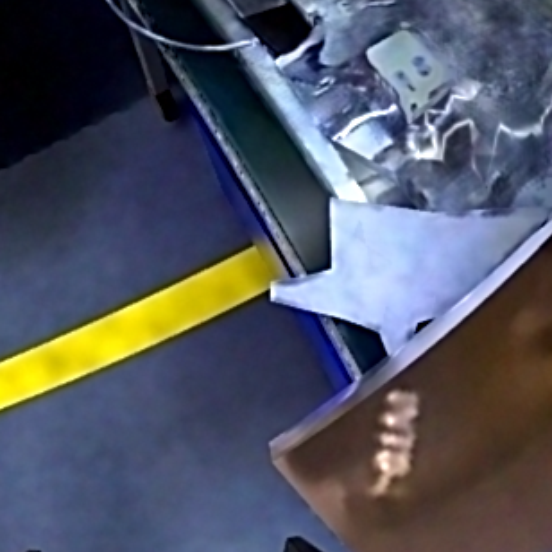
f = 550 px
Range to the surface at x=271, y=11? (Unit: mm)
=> 437 millimeters or so.
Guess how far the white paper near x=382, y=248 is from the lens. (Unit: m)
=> It's 0.380 meters away.
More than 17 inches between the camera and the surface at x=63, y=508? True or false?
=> True
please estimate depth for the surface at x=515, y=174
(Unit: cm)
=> 37.6 centimeters, roughly.
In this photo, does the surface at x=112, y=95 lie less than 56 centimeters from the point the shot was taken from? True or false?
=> False
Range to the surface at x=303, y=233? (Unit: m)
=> Looks like 0.416 meters.
